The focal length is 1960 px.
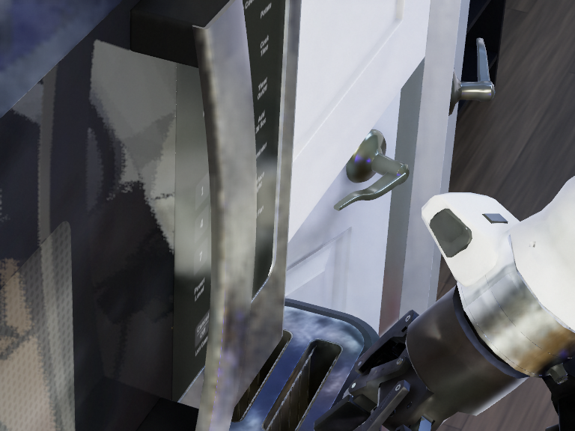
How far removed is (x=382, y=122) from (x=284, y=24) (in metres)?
1.263

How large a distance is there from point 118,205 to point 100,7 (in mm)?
106

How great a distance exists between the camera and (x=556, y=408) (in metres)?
1.260

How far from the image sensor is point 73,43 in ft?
2.466

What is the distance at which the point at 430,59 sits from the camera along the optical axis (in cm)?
226.9

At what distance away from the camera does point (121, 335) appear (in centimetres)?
88.3

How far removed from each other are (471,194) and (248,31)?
1.205ft

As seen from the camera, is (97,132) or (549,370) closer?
(97,132)

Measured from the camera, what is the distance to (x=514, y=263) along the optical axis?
1197 millimetres

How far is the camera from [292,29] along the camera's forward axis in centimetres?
99.5

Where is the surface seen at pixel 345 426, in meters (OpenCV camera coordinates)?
(0.040, 0.145, 1.350)

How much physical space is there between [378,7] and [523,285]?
301 mm

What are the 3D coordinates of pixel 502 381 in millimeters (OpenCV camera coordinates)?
(134, 104, 1230)

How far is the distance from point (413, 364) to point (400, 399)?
0.110 ft

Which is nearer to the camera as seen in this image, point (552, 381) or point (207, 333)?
point (207, 333)

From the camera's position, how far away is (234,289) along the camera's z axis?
867 millimetres

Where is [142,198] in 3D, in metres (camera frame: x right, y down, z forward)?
(-0.064, -0.007, 0.864)

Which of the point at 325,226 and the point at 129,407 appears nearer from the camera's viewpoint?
the point at 129,407

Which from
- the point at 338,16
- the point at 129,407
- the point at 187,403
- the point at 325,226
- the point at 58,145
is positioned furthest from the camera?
the point at 325,226

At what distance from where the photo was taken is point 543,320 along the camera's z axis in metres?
1.190

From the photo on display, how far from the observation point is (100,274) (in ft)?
2.758

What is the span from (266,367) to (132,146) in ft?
3.022

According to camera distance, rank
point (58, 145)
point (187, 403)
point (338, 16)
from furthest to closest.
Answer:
point (338, 16) > point (187, 403) > point (58, 145)
